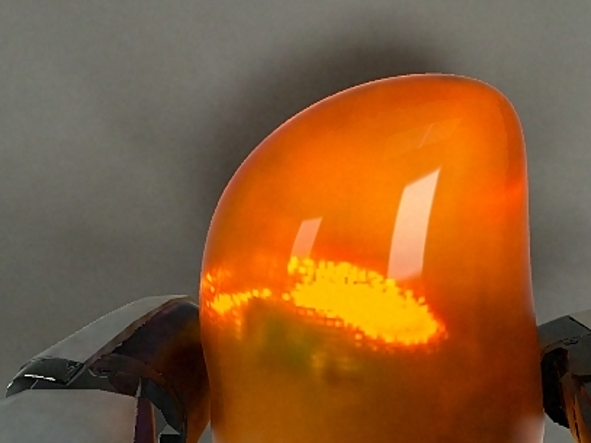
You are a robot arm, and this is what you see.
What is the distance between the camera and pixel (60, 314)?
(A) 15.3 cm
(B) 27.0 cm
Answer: B
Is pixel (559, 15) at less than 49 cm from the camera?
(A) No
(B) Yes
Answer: B
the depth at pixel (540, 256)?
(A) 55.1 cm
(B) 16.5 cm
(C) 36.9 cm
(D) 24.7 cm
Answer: D
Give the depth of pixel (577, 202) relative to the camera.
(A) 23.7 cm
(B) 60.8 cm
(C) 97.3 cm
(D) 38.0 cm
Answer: A
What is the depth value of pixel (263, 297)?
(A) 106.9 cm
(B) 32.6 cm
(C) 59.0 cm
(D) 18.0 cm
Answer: D
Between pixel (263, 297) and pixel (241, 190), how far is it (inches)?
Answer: 0.7 in
